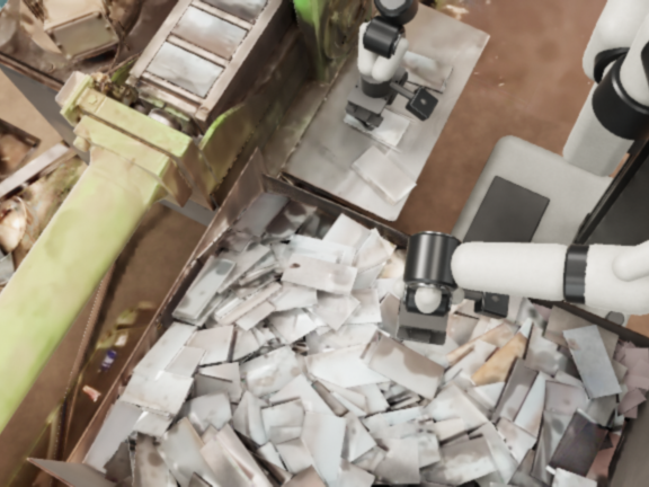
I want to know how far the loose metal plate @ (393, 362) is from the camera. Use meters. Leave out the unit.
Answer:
1.23
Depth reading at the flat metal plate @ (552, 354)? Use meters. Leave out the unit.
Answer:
1.23
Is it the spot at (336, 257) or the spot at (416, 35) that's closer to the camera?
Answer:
spot at (336, 257)
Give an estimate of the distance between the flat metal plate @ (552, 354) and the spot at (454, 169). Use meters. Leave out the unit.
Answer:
1.02
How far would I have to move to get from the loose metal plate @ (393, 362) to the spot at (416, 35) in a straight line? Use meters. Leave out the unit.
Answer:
0.67
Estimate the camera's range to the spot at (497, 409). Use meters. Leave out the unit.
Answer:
1.20
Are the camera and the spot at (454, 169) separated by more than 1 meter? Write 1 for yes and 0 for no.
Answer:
1
